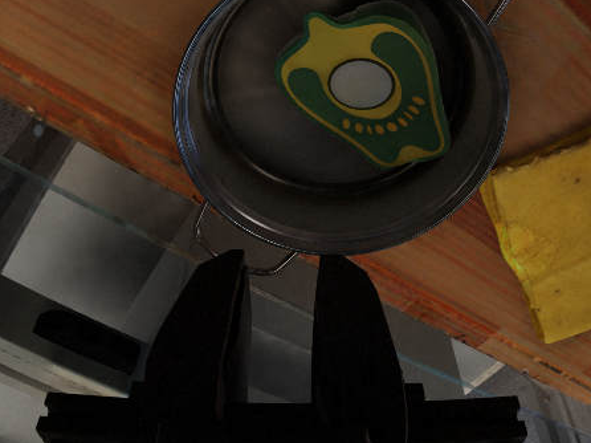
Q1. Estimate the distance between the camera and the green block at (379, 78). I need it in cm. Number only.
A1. 16.9

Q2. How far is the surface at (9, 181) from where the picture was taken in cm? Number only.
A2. 40.3

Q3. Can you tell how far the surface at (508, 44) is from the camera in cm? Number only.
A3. 18.6

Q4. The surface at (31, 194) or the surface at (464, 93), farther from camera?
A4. surface at (31, 194)

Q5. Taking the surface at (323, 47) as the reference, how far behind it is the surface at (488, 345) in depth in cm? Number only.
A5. 11.2

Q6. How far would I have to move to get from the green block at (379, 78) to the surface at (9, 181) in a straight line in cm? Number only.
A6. 33.3

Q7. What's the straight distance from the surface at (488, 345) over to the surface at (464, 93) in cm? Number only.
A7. 13.6

